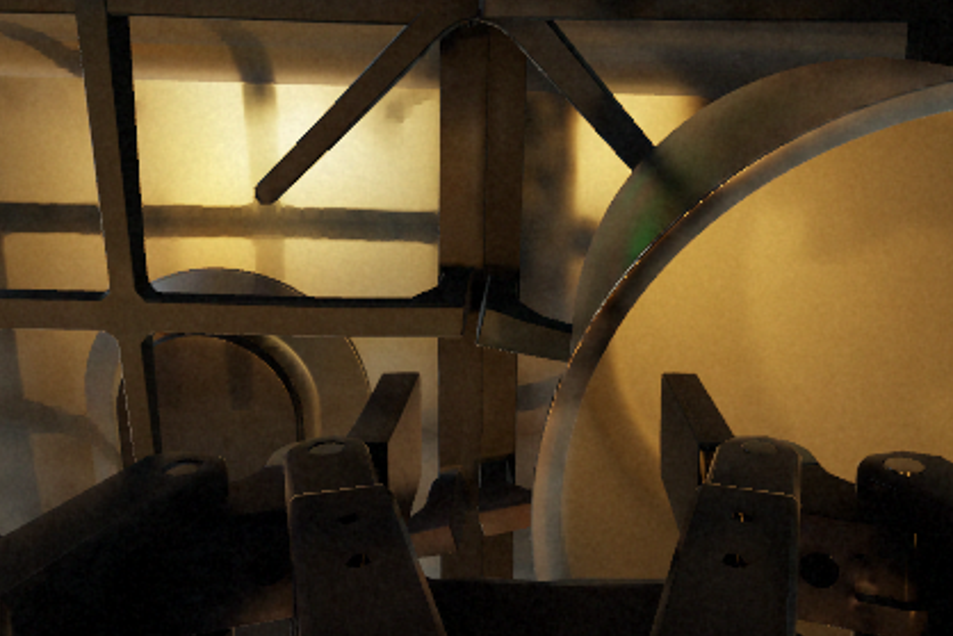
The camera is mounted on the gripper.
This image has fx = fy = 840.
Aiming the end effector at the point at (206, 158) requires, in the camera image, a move up.
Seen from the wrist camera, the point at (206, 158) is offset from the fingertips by 5.0 in to the left.
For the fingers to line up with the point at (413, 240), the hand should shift 1.9 in to the left.
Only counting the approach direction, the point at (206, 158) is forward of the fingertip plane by 6.4 in.
